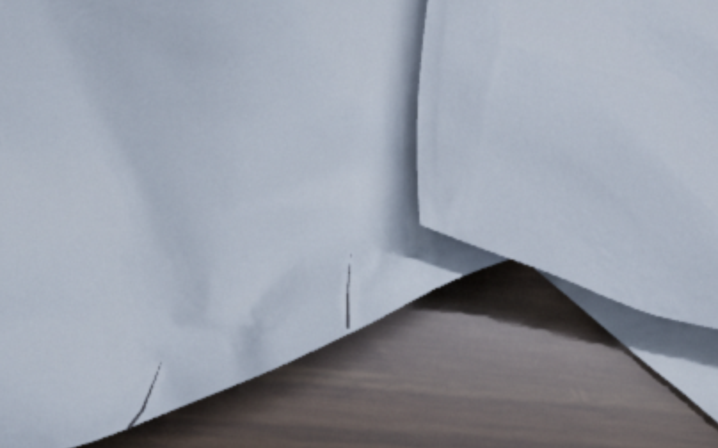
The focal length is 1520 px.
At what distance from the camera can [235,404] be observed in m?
0.446

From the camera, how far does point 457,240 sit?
43.7 cm

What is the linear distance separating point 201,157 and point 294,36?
0.047 metres

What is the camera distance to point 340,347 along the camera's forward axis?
1.484 ft

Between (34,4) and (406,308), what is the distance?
0.465 ft

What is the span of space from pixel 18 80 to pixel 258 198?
7.8cm

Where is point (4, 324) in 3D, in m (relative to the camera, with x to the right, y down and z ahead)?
(-0.094, 0.027, 0.406)

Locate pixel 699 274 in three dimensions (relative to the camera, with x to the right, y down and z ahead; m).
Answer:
(0.099, 0.015, 0.442)

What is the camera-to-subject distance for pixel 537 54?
0.445m

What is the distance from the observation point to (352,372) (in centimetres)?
45.2

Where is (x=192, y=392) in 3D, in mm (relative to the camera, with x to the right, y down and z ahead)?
(-45, 45, 409)

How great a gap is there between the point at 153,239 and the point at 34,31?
7.5cm

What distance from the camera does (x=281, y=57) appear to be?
449mm

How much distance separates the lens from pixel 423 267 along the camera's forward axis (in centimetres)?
43.1

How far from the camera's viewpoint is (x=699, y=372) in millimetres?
461

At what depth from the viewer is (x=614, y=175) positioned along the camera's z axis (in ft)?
1.453
